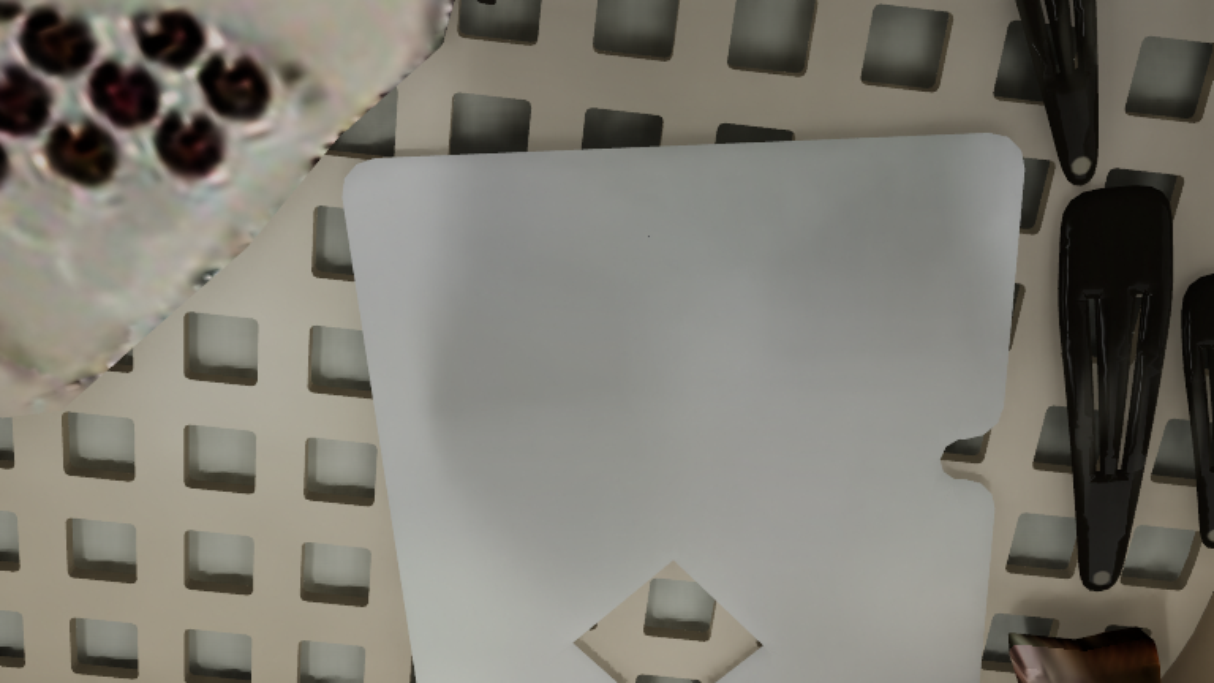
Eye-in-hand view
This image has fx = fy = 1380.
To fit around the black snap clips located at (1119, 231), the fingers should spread 10 millimetres.
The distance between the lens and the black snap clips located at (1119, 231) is 149 millimetres.
